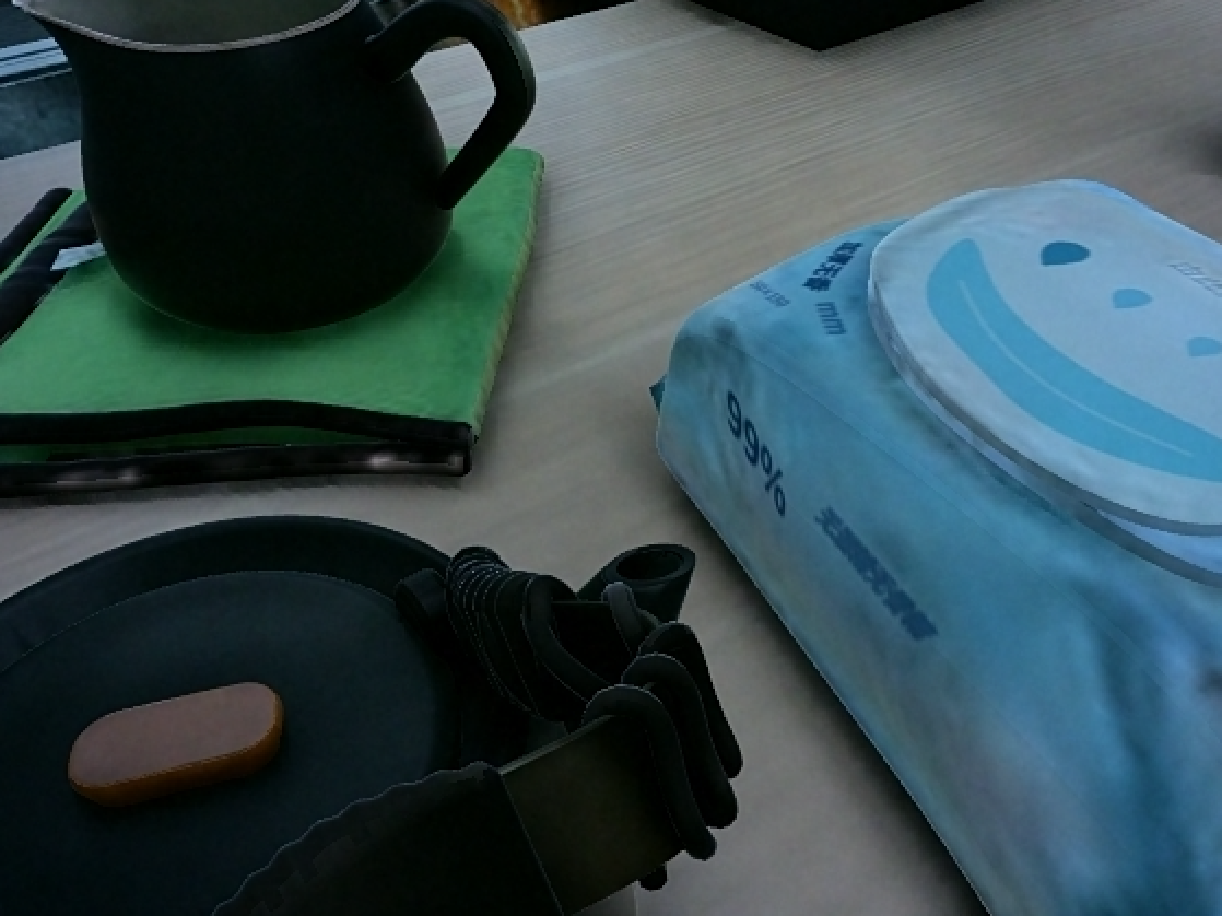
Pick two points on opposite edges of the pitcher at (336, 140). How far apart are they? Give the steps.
Actual span ≈ 10.5 cm
Edge pixels: (83, 173), (530, 115)
Span in the image = sqrt((530 - 83)^2 + (173 - 115)^2) = 451 px
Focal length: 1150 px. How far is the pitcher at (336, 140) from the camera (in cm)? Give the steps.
Depth = focal length * actual span / span in the image = 1150 * 10.5 / 451 = 26.8 cm
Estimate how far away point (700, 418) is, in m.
0.232
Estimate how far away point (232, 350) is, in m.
0.287
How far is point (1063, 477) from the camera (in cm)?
16.2
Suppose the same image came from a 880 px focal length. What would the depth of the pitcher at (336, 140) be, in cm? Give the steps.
Depth = focal length * actual span / span in the image = 880 * 10.5 / 451 = 20.5 cm
